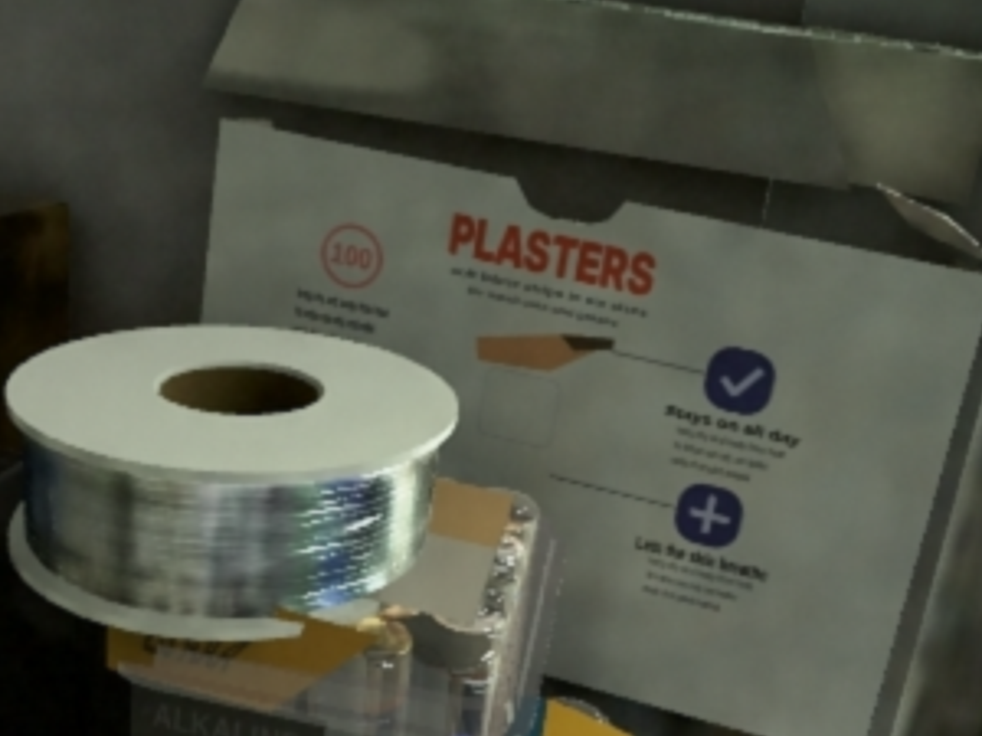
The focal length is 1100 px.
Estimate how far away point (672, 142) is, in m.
0.225
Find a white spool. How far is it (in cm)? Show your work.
Location: (322, 430)
Opposite edges: (23, 484), (435, 484)
Apparent size = 435 - 23 = 412 px
Actual size ≈ 5.2 cm
Distance = focal length · actual size / apparent size = 1100 · 5.2 / 412 = 13.9 cm
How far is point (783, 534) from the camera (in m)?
0.211
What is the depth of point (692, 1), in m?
0.226
